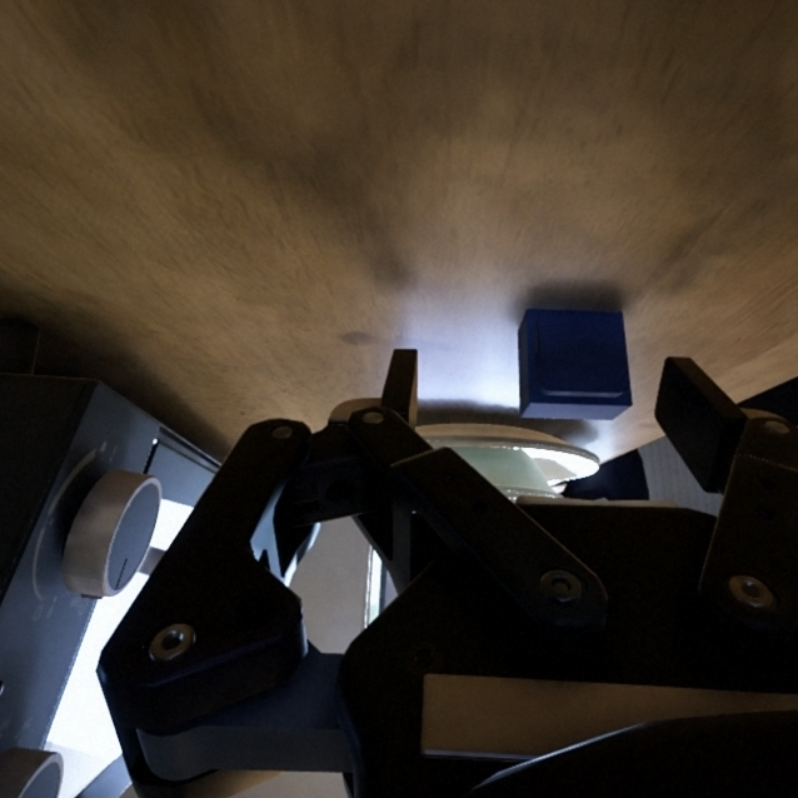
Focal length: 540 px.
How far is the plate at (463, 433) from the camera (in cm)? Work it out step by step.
Real span ≈ 9.7 cm
Opposite edges: (417, 426), (582, 448)
Apparent span = √((582 − 417)² + (448 − 426)²) = 166 px
Depth = focal length × real span / apparent span = 540 × 9.7 / 166 = 31.6 cm
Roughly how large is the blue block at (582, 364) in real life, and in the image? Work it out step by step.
Real span ≈ 3.6 cm
Opposite edges: (517, 364), (627, 364)
Apparent span = 627 − 517 = 110 px
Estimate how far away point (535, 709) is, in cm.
6.2
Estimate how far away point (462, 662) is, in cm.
6.8
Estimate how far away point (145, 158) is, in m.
0.111
